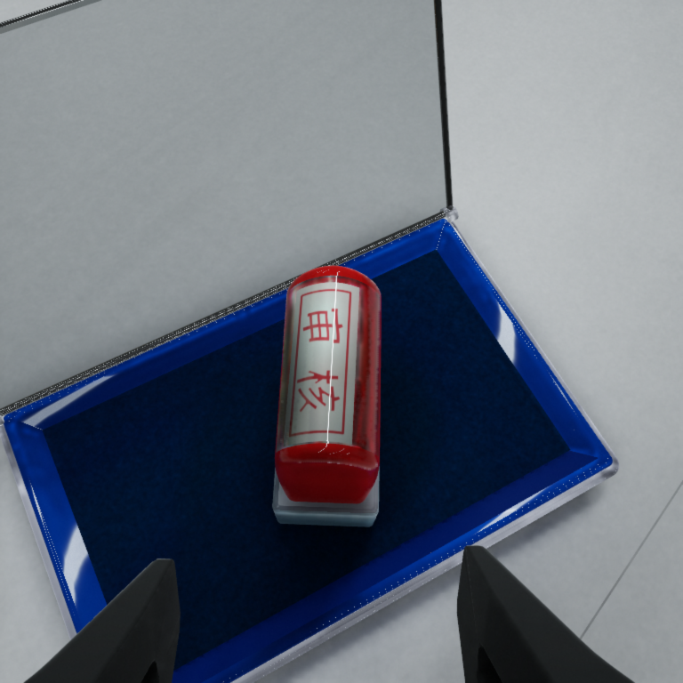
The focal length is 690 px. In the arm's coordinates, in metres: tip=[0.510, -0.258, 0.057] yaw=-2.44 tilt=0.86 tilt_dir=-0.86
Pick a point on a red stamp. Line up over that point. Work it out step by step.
Red stamp: at (342, 413)
Where the gripper would land: (320, 598)
Offset right in the picture ≈ 0.004 m
Offset up in the picture ≈ 0.028 m
Picture right, in the arm's axes = (cos(yaw), sin(yaw)) = (cos(-2.44), sin(-2.44)) = (-0.764, -0.645)
Picture up, in the arm's axes = (-sin(yaw), cos(yaw)) = (0.645, -0.764)
Move = offset right × picture right + offset up × picture up = 0.004 × (-0.764, -0.645) + 0.028 × (0.645, -0.764) = (0.015, -0.024) m
Goal = tip + move = (0.510, -0.258) + (0.015, -0.024) = (0.525, -0.282) m
Length of the move = √(0.015² + (-0.024)²) = 0.028 m
Lined up already (within 0.02 m)? 0.028 ≥ 0.02, so no
